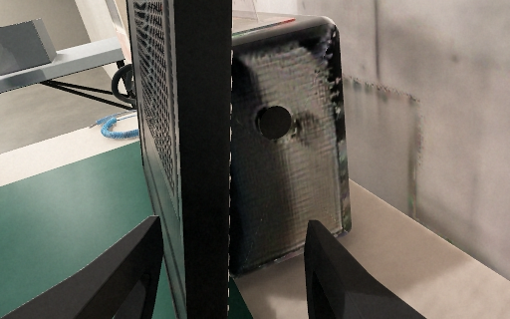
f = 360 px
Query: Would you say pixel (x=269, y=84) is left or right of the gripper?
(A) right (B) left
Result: (A) right
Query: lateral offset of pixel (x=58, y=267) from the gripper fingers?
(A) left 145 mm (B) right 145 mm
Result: (A) left 145 mm
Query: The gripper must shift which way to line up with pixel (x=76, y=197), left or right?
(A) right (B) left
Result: (B) left
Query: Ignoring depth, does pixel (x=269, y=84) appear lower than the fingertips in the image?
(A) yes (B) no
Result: (B) no
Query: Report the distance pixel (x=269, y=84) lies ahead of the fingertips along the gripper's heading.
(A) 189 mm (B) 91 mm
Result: (B) 91 mm
